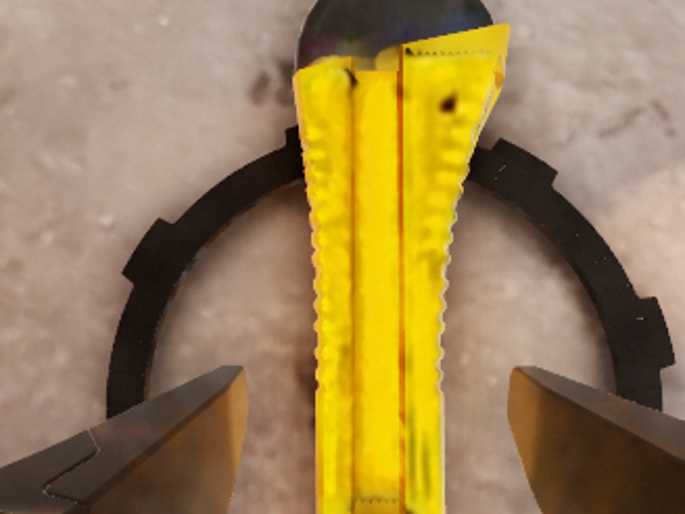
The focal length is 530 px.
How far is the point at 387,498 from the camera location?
0.311 ft

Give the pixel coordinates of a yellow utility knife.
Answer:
(391, 51)

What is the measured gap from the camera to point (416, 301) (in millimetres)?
99

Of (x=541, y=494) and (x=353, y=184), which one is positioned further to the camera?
(x=353, y=184)

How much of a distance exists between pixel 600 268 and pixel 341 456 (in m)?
0.07

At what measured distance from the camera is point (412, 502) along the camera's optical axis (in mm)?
93

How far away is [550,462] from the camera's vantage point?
78 millimetres

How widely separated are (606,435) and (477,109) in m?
0.06

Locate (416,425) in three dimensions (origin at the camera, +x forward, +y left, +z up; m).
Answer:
(0.095, -0.013, -0.030)

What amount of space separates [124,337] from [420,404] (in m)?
0.06

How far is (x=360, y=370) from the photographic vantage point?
0.322 ft

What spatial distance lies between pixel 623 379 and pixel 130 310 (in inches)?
4.07

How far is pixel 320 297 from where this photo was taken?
100 mm

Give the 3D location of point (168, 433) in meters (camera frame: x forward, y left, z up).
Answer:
(0.061, 0.020, -0.020)

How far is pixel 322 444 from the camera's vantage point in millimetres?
95

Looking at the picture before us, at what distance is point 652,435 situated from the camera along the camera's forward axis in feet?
0.20

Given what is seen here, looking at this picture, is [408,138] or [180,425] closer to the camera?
[180,425]

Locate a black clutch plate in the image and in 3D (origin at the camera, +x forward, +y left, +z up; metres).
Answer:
(531, 199), at (0.115, -0.040, 0.012)
